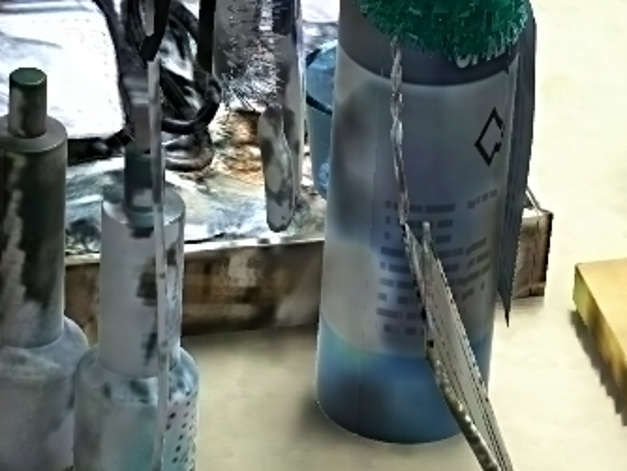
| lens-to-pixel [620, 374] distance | 1.74 meters |
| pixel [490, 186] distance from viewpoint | 1.66 meters |
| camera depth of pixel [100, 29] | 1.87 meters |
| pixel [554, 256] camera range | 1.83 meters |
